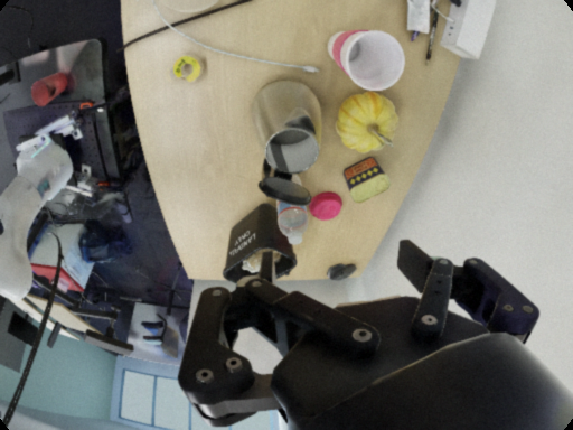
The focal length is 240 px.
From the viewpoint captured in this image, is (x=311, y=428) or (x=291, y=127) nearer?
(x=311, y=428)

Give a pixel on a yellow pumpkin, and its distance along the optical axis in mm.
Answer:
[362,117], 435 mm

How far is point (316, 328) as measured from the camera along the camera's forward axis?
74 millimetres

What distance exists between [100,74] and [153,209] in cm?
150.6

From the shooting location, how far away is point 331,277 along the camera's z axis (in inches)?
36.47

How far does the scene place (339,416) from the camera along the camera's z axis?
0.112 feet

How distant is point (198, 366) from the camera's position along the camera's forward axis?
0.061 metres

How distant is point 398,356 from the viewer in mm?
62

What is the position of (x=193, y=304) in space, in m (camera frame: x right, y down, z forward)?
(-0.409, 0.390, 0.958)

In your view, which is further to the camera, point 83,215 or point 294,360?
point 83,215

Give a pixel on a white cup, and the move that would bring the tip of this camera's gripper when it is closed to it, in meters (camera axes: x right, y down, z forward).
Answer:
(369, 65), offset (0.109, -0.284, 0.178)

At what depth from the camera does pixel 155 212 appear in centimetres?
174.1

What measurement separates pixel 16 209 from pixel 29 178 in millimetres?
90

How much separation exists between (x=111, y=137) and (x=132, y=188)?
1256 millimetres

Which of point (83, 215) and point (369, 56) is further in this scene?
point (83, 215)

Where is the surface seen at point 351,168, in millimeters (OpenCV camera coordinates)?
(162, -115, 579)

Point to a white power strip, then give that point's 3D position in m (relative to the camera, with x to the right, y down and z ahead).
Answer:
(460, 37), at (0.346, -0.352, 0.298)

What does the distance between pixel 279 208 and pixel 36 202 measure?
23.34 inches

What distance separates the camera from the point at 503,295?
0.072 m

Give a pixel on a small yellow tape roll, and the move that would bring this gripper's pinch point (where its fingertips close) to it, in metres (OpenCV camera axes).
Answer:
(179, 69), offset (-0.237, -0.300, 0.201)

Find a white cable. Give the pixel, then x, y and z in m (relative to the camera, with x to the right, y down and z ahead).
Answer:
[304, 68], at (0.036, -0.282, 0.408)

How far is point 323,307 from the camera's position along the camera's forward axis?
0.271ft
